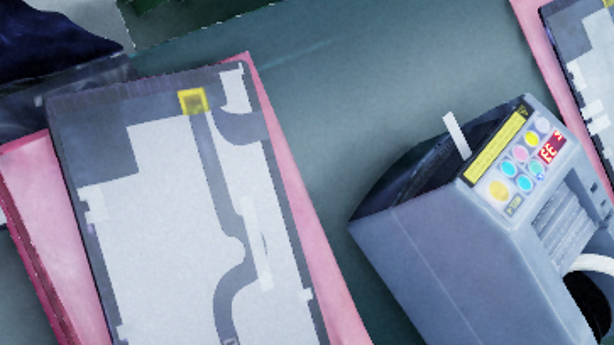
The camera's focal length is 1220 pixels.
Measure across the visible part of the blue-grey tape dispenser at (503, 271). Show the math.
True size ≈ 16.5 cm
Opposite edges: (418, 331), (608, 199)
Size in the image = √((608 − 418)² + (331 − 199)²) = 231 px
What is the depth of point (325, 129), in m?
0.880
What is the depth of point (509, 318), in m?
0.822
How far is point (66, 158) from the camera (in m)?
0.699
